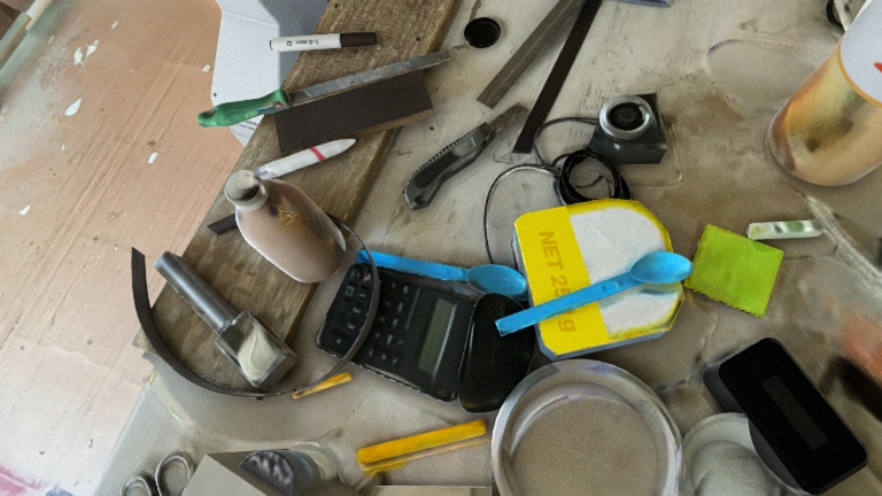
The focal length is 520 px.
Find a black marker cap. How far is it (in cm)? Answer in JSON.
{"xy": [370, 39], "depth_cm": 63.2}
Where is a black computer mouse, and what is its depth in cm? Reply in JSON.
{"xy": [490, 351], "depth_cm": 48.0}
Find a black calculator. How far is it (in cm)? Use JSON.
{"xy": [405, 351], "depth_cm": 50.1}
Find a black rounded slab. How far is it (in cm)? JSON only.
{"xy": [768, 395], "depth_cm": 43.0}
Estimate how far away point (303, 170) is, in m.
0.591
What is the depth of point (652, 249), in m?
0.490
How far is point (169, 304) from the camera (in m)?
0.548
